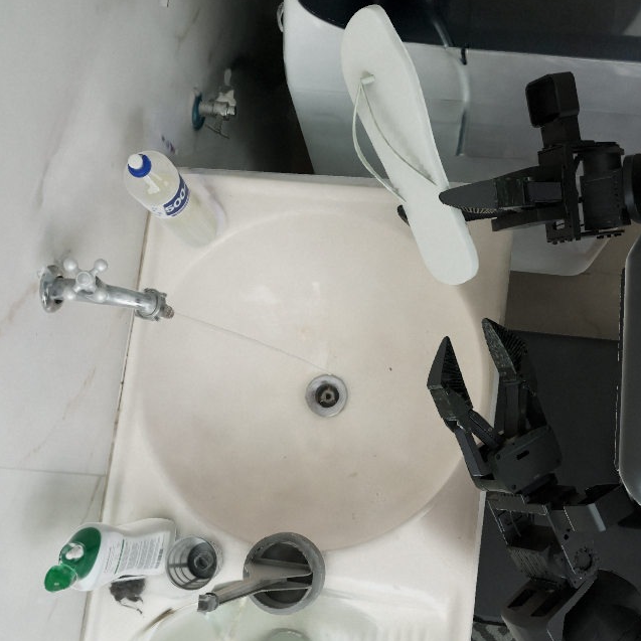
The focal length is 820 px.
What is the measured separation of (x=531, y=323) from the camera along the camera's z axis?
1921 mm

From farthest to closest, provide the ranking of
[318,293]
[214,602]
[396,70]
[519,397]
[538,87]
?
[318,293] → [538,87] → [519,397] → [396,70] → [214,602]

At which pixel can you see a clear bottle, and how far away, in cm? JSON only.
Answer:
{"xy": [176, 211], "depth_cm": 99.9}

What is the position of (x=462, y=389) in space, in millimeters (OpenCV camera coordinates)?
(141, 69, 804)

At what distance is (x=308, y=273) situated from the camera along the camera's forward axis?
1.202 meters

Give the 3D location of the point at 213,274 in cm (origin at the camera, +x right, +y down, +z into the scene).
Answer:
(-14.9, -6.3, 116.3)

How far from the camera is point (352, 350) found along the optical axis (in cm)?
122.7

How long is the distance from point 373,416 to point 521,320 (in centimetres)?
84.2

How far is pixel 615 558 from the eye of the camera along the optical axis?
4.906ft

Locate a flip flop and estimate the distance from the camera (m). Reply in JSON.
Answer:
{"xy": [405, 147], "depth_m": 0.792}

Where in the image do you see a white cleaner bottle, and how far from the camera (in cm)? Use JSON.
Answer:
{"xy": [151, 540], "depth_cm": 95.8}

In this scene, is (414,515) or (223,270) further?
(223,270)

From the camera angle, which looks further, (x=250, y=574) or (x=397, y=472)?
(x=397, y=472)

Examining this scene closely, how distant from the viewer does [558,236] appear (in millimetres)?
884

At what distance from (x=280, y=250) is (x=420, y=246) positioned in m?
0.363

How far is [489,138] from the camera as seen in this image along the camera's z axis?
4.187 ft

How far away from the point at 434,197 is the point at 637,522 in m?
0.862

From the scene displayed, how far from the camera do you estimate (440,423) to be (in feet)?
3.632

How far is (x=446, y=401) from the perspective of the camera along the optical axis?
0.794 m

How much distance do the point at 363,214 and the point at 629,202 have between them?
35.3 centimetres
